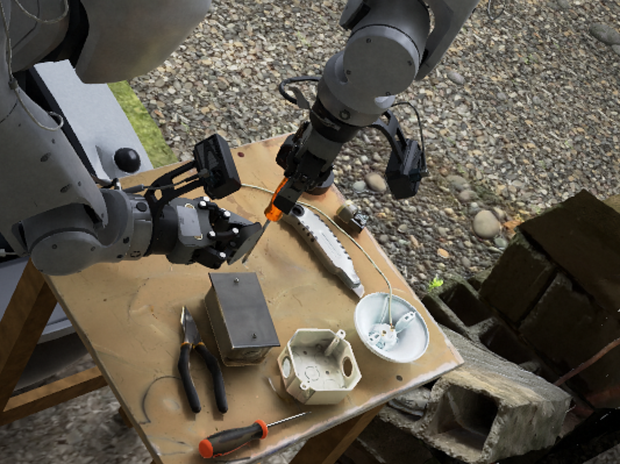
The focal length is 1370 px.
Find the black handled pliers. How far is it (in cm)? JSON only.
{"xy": [213, 363], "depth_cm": 163.8}
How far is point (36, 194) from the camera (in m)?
1.391
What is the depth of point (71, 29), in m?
1.741
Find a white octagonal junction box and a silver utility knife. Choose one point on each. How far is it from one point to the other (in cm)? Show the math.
White octagonal junction box: pixel (312, 363), depth ≈ 171.8 cm
Silver utility knife: pixel (327, 241), depth ≈ 184.2 cm
Gap in the image plane ≈ 15.4 cm
Depth gap = 184.2 − 171.8 = 12.4 cm
Straight-line distance = √(gap in the image plane² + depth gap²) = √(15.4² + 12.4²) = 19.8 cm
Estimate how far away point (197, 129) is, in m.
3.011
